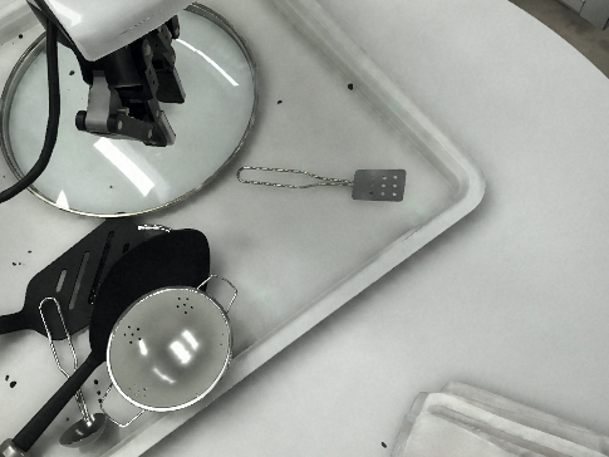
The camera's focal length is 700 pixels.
Estimate the distance from the camera to point (585, 440).
A: 0.26 meters
B: 0.14 meters
C: 0.49 meters
D: 0.94 meters
C
Estimate how far the black spatula at (38, 286) lies from the black utensil at (113, 294) in the physical scene.
A: 0.13 meters
B: 0.08 meters
B
Looking at this photo, what's the depth of the black utensil at (113, 294)?
A: 0.57 meters
B: 0.95 meters
A
Distance of the small ladle at (91, 427) from the lens?
A: 0.55 meters
B: 0.35 meters
A
